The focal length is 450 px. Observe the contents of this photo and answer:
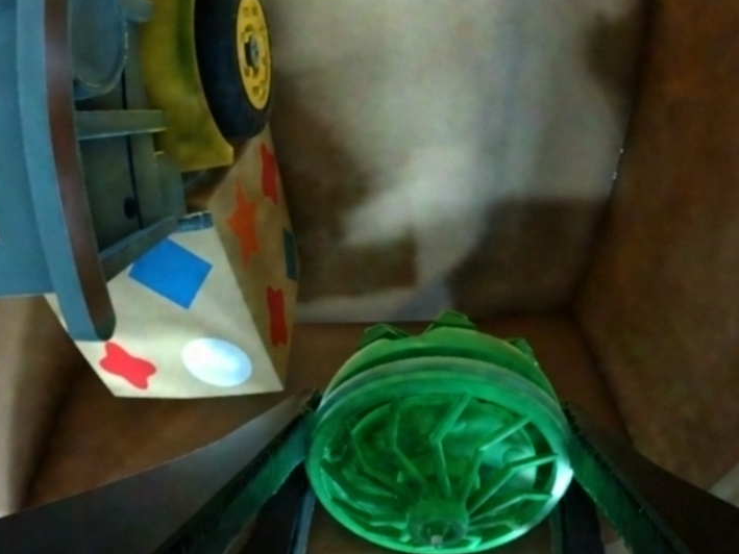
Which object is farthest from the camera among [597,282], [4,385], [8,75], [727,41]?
[597,282]

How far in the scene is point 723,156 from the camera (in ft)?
0.238

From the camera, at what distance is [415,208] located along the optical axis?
0.127m

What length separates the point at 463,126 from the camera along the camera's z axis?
0.111 metres

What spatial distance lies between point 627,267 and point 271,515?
0.375ft

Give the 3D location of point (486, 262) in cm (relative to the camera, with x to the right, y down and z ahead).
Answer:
(3.7, -0.4, 14.0)

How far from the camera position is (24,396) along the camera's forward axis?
4.01 inches

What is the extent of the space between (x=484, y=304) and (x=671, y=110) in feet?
0.291

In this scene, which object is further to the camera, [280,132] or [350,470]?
[280,132]

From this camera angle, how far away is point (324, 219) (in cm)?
12.9

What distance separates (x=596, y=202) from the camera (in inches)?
4.98

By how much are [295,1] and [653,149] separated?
0.100 meters

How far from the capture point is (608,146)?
114 millimetres

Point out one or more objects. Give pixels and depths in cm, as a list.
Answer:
- green round toy (441, 432): 6.7 cm

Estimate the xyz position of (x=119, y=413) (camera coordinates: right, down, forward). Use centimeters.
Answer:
(-7.9, 4.4, 12.2)

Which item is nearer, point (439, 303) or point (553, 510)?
point (553, 510)

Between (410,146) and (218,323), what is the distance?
0.220ft

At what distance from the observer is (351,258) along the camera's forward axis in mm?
138
